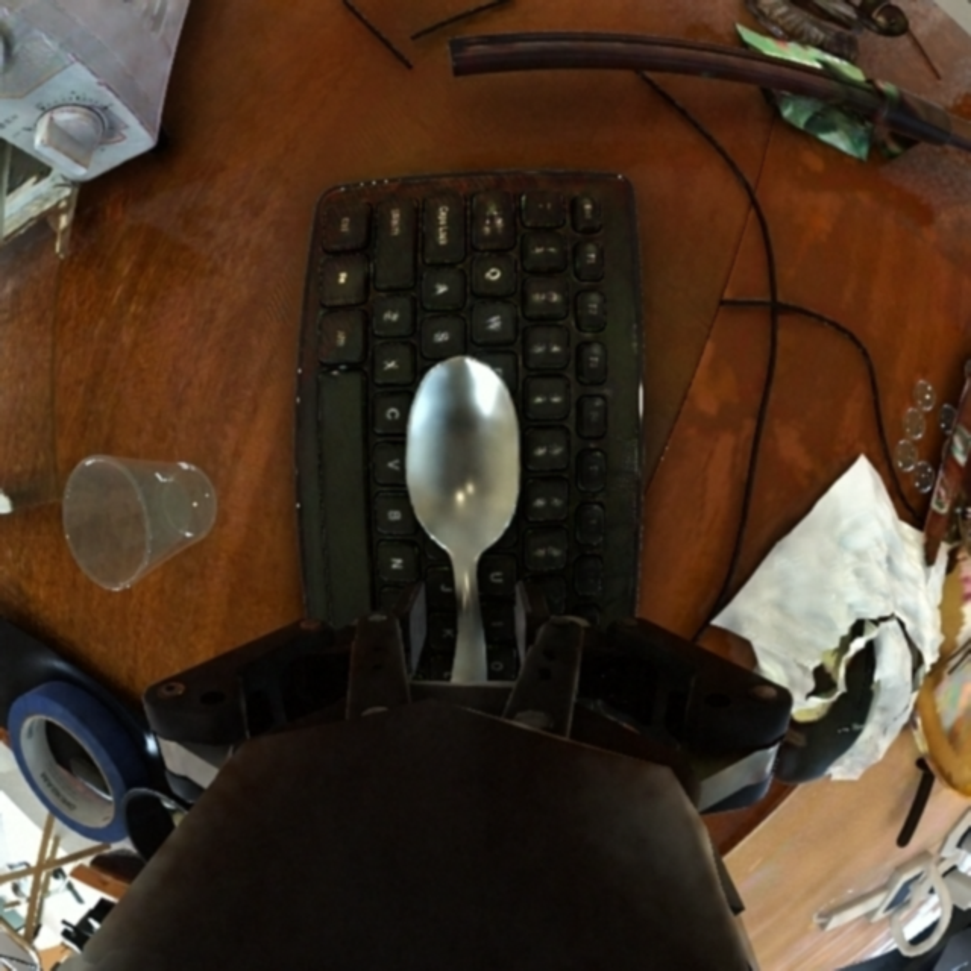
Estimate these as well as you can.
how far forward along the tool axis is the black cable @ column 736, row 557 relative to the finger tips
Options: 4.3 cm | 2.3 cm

2.3 cm

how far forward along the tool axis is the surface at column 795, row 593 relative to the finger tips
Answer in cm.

0.7 cm.

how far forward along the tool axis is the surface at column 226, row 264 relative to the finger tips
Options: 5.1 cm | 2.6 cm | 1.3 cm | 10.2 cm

2.6 cm

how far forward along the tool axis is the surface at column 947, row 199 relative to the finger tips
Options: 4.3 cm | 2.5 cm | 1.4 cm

2.5 cm

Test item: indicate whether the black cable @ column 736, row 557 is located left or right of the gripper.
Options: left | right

right

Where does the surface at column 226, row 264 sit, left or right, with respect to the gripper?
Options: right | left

left

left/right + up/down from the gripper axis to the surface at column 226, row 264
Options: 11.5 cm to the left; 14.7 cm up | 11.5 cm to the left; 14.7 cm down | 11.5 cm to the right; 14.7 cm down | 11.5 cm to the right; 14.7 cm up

11.5 cm to the left; 14.7 cm up

